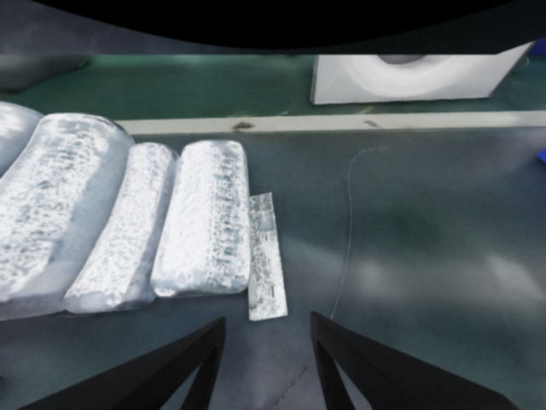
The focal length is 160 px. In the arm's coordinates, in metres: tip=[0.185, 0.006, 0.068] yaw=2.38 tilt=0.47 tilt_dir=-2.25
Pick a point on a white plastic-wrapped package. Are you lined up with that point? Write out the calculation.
White plastic-wrapped package: pixel (217, 219)
Spot straight below the gripper: (272, 312)
Offset right in the picture ≈ -0.050 m
Offset up in the picture ≈ 0.077 m
Picture right, in the arm's axes = (cos(yaw), sin(yaw)) = (cos(2.38), sin(2.38)) = (-0.724, 0.690)
Picture up, in the arm's axes = (-sin(yaw), cos(yaw)) = (-0.690, -0.724)
Move = offset right × picture right + offset up × picture up = -0.050 × (-0.724, 0.690) + 0.077 × (-0.690, -0.724) = (-0.017, -0.090) m
Target = tip + move = (0.185, 0.006) + (-0.017, -0.090) = (0.168, -0.084) m
Distance to move = √((-0.017)² + (-0.090)²) = 0.092 m
Lined up (within 0.02 m)? 0.092 ≥ 0.02, so no
